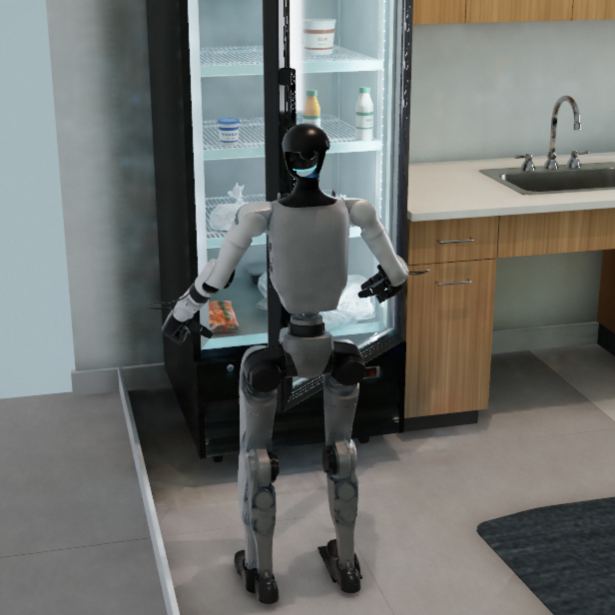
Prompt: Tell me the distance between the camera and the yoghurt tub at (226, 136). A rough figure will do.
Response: I'd say 345 cm.

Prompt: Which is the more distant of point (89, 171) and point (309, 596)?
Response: Farther: point (89, 171)

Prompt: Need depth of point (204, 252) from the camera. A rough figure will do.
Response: 344 cm, roughly.

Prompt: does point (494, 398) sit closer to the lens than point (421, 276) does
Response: no

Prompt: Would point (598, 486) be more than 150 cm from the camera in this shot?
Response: yes

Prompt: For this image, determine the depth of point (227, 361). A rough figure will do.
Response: The camera is 350 cm from point (227, 361).

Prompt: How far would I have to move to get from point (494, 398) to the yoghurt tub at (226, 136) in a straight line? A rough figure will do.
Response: ~161 cm

